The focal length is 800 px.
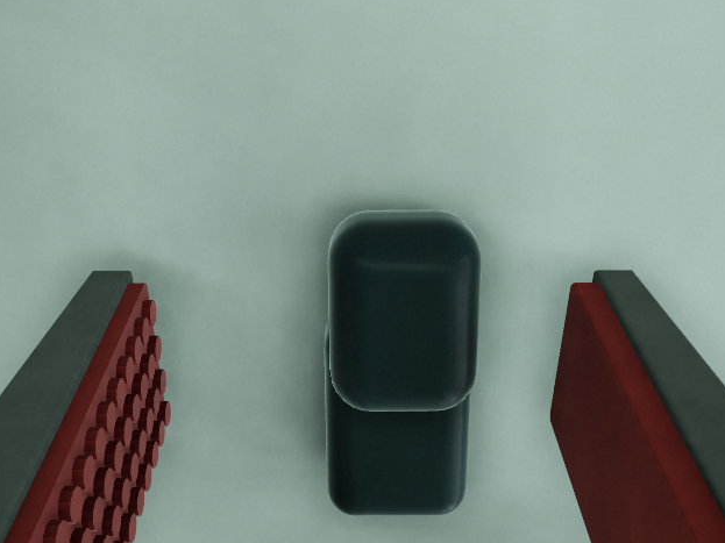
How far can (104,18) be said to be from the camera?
0.101m

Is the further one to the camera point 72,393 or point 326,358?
point 326,358

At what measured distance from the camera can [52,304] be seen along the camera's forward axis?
0.374 feet

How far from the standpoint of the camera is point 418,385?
92 millimetres

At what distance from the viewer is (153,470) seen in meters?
0.123

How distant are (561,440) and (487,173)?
3.6 centimetres

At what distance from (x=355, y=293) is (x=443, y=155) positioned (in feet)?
0.094

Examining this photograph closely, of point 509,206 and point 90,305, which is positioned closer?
point 90,305

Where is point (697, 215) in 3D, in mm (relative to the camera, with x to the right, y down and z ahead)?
(46, -8, 111)

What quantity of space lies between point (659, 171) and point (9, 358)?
0.315ft

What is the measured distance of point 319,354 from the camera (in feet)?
0.384

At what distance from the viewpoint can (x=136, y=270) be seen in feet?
0.369

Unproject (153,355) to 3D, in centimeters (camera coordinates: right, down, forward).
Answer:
(-2.5, 1.0, 9.5)

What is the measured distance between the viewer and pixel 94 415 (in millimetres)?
76

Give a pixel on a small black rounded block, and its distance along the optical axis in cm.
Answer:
[419, 427], 10.6 cm

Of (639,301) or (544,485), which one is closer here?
(639,301)

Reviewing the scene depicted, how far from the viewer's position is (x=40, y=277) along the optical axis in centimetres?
11.3
